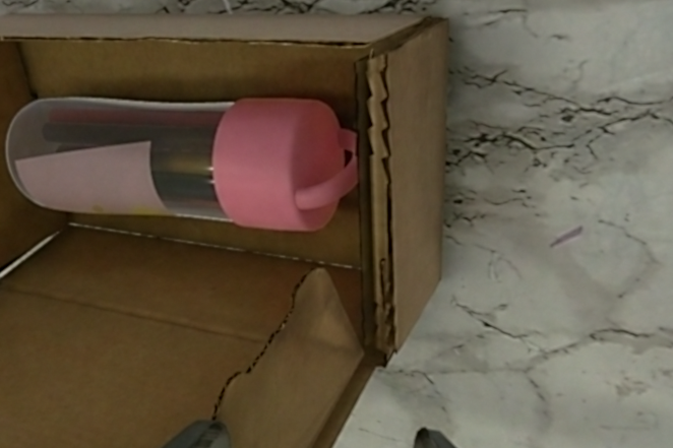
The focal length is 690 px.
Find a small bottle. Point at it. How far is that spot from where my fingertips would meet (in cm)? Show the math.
Where the fingertips would meet: pixel (320, 424), depth ≈ 13.8 cm
Small bottle: pixel (71, 132), depth ≈ 24.4 cm
Ahead = object depth − fingertip depth = 24.4 − 13.8 = 10.6 cm
Right of the fingertips ≈ -9.0 cm
Down from the fingertips ≈ -8.8 cm
Total distance = √(ahead² + right² + down²) = √(10.6² + (-9.0)² + (-8.8)²) = 16.5 cm
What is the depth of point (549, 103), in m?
0.209
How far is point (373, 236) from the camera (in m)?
0.198
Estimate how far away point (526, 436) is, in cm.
27.9
